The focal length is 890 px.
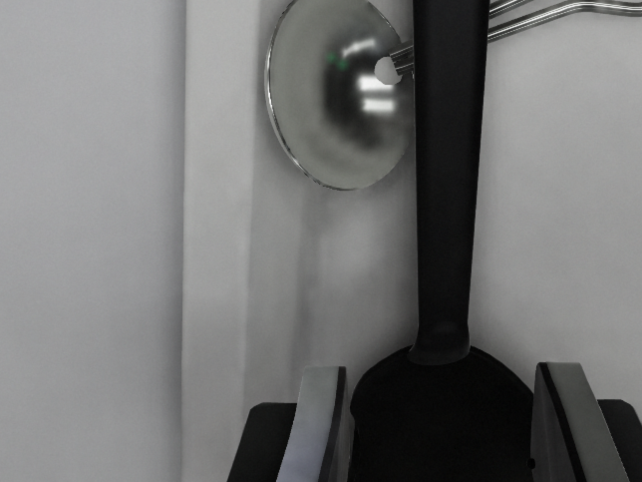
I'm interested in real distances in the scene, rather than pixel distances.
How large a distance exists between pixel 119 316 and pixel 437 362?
0.252ft

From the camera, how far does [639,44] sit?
0.171 meters

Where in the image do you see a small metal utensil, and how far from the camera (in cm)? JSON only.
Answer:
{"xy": [325, 81], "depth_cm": 17.6}

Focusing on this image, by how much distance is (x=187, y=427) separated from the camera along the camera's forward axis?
7.37 inches

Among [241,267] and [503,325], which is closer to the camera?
[241,267]

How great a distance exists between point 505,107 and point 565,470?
9.1 cm

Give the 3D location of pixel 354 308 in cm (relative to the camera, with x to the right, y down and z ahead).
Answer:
(0.8, 1.5, 19.7)

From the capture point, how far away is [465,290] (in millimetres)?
167

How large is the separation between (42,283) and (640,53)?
0.461 ft

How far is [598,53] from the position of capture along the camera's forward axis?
172 millimetres

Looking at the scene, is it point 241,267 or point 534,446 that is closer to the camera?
point 534,446

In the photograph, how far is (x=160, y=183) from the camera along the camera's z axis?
0.198m

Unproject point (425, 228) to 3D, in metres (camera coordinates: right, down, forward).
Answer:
(0.019, -0.002, 0.164)

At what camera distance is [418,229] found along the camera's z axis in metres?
0.165

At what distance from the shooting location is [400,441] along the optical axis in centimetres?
20.2

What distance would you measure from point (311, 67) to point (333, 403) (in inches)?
3.10

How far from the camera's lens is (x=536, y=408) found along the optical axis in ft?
0.421
